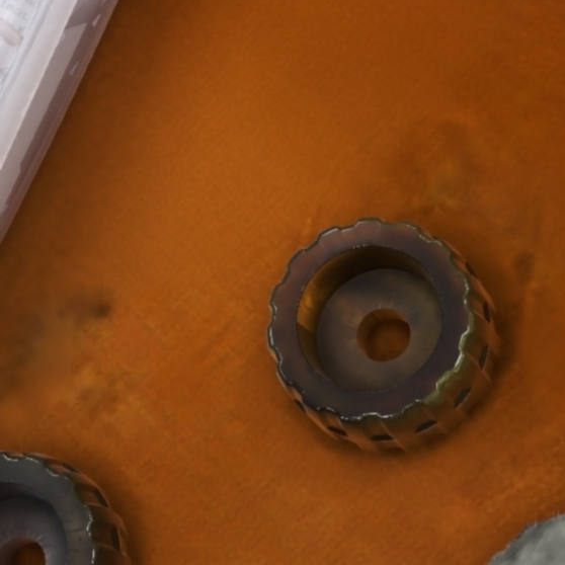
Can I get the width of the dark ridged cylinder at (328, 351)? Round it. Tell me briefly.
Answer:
Best guess: 6 cm.
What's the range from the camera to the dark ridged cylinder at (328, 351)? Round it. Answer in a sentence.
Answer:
It's roughly 70 cm from the lens.
